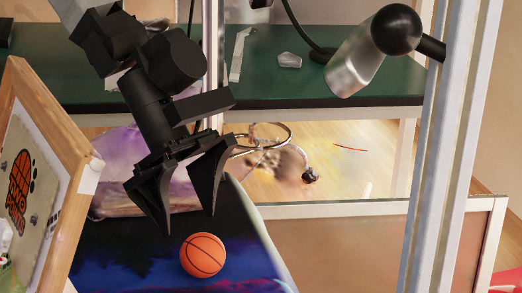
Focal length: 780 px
The breadth of the orange basketball at 197,258 is about 0.060 meters.
The depth of the orange basketball at 197,258 is 1.015 meters.
